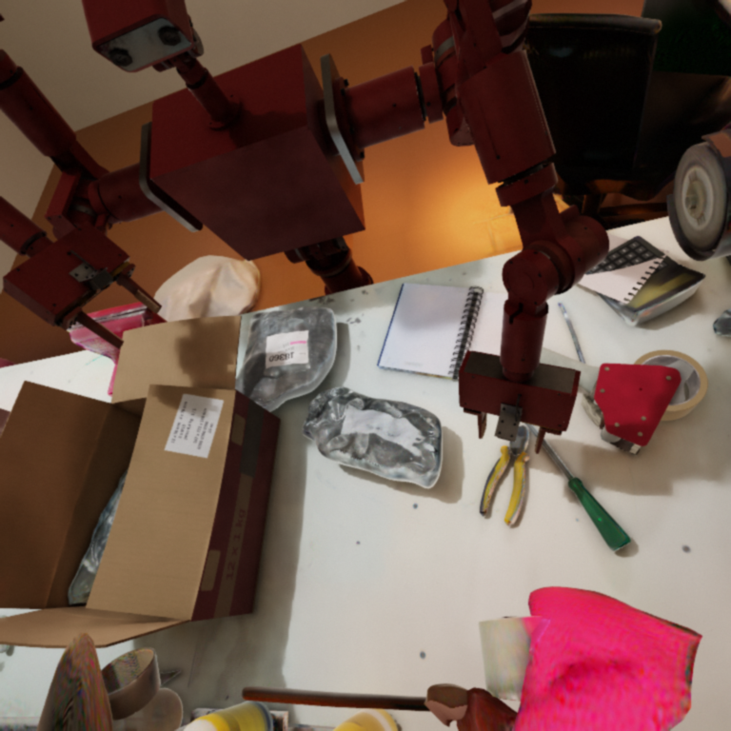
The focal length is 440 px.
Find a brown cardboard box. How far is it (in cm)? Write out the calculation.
Position in the image: (60, 492)
Edges: (140, 327), (140, 636)
Apparent span = 636 - 327 = 309 px
True span ≈ 52.5 cm
Distance = focal length · true span / apparent span = 440 · 52.5 / 309 = 74.8 cm
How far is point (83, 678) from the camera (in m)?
0.344
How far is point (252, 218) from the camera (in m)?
0.850
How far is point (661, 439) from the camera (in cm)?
66.7
